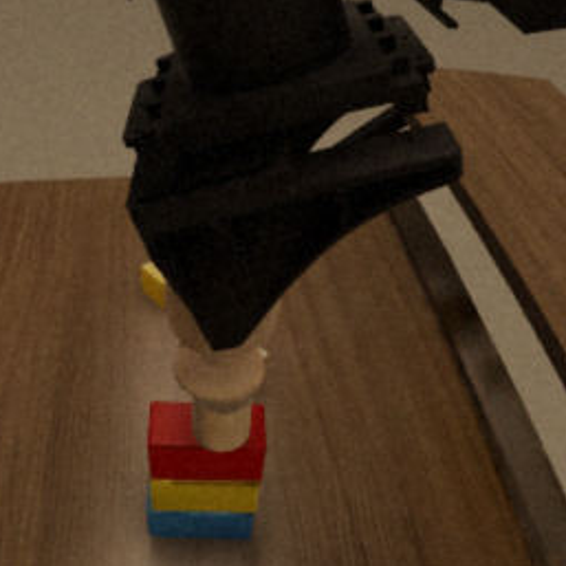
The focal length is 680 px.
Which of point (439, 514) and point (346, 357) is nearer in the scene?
point (439, 514)

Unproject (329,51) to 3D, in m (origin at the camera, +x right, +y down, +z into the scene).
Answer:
(0.015, -0.070, 0.197)

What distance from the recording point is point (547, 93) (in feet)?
2.132

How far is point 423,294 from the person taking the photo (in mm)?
585

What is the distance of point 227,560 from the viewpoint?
0.373 metres

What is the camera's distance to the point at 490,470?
1.451 feet

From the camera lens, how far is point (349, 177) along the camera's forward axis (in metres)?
0.193

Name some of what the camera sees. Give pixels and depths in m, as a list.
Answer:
- yellow block (225,492): 0.352 m
- red block (175,426): 0.337 m

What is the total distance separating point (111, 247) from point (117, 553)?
303mm

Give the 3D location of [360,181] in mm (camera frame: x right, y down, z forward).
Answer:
(22, -29, 193)

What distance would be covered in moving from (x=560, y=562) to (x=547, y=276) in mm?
183

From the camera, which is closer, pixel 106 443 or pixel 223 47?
pixel 223 47

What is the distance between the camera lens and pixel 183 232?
222 mm

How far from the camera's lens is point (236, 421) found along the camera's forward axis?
31.5 cm

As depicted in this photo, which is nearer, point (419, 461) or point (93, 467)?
point (93, 467)

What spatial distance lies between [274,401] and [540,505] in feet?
0.659

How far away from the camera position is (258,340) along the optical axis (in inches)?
10.79

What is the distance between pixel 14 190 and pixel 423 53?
21.96 inches
